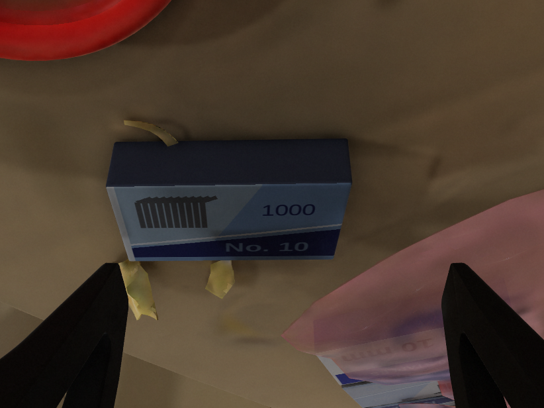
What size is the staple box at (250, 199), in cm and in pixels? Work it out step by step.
Actual span: about 5.3 cm
Edge pixels: (110, 201), (348, 198)
Apparent span = sqrt((348 - 110)^2 + (201 - 198)^2) = 238 px
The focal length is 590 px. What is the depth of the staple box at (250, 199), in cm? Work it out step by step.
Depth = focal length * actual span / apparent span = 590 * 5.3 / 238 = 13.1 cm
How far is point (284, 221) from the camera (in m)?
0.139
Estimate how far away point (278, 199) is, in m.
0.131
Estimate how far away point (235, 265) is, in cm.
18.4
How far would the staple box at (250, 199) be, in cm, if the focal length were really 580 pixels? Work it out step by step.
Depth = focal length * actual span / apparent span = 580 * 5.3 / 238 = 12.9 cm
